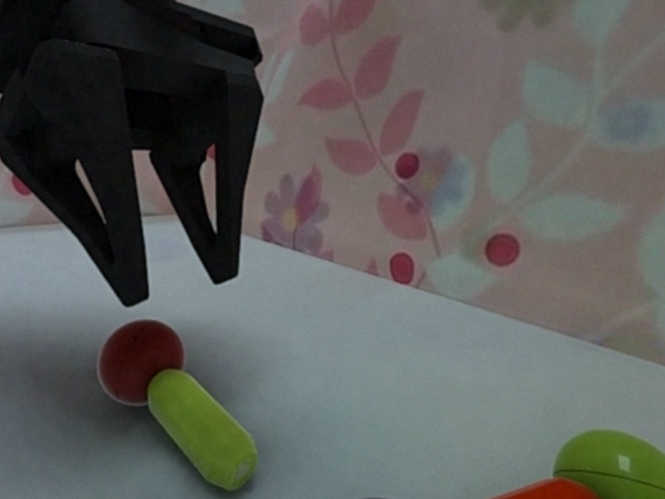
Which one is less deep in the scene, the green ball @ (641,485) or the red ball @ (140,350)?
A) the red ball
B) the green ball
=> B
Let me know the length of the yellow-green stick @ (186,405).
A) 5.1 centimetres
B) 1.5 centimetres
C) 2.2 centimetres
D) 3.4 centimetres
=> A
